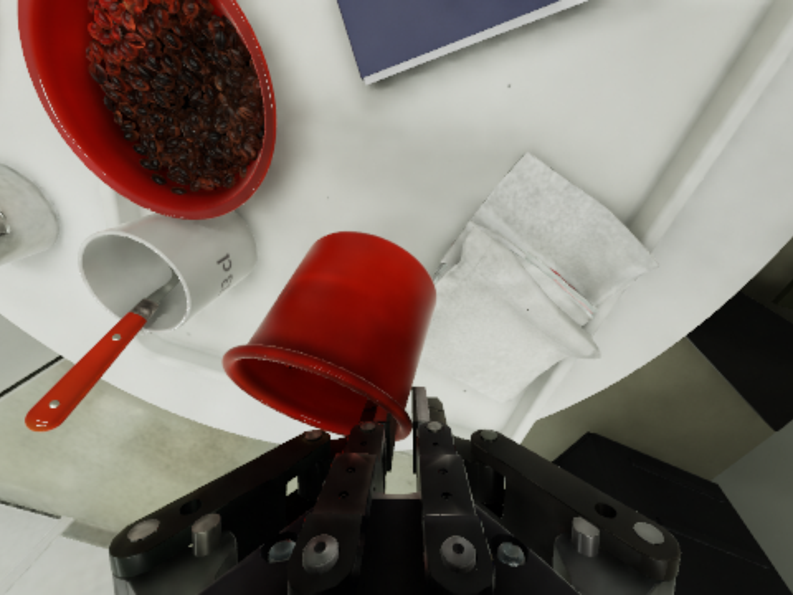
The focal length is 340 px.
The white cloth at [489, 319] right of the gripper?
A: Yes
B: No
=> A: Yes
Based on the wrist camera, what up or down move of the end effector aligns it with the white cloth? Measure in millimeters.
=> up by 12 millimetres
Distance, please: fingertips to the red bowl at [83, 113].
A: 74 millimetres
B: 150 millimetres
C: 37 millimetres
D: 301 millimetres
=> D: 301 millimetres
In the direction the gripper is pointing, how far off is the white cloth?
A: 40 millimetres
B: 21 millimetres
C: 149 millimetres
D: 77 millimetres
=> C: 149 millimetres
